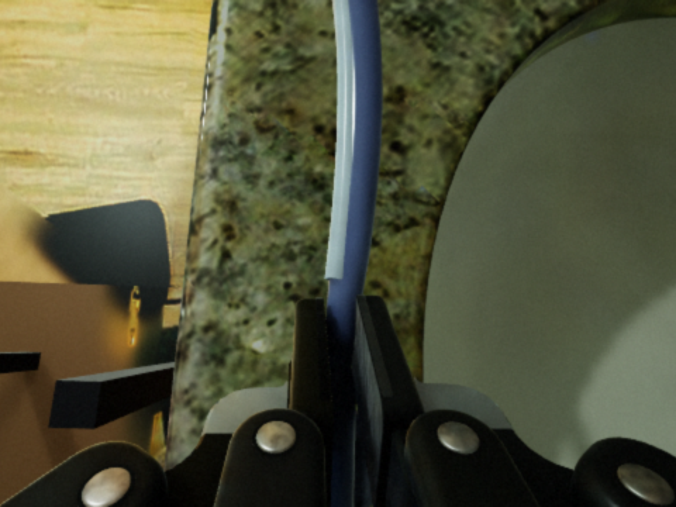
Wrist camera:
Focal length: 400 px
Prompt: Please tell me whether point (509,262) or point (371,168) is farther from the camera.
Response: point (509,262)

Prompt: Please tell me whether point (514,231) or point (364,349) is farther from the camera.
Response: point (514,231)

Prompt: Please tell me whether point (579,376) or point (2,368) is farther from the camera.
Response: point (2,368)

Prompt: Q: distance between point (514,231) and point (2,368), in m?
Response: 0.968

